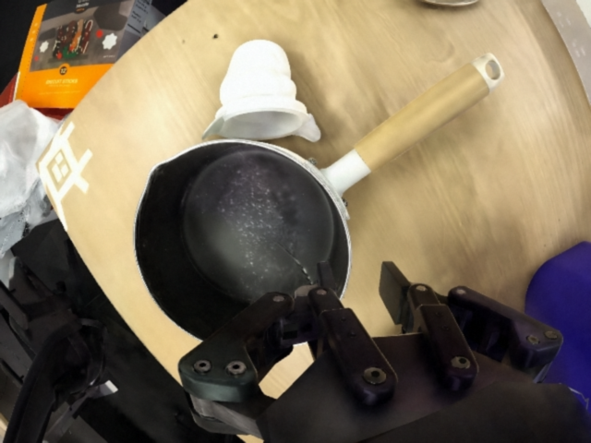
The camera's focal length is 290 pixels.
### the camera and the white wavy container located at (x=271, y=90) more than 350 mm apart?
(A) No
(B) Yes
(A)

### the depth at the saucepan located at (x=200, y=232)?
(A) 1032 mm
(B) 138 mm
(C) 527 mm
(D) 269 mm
(D)

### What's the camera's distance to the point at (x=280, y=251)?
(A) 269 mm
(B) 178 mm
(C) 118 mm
(A)

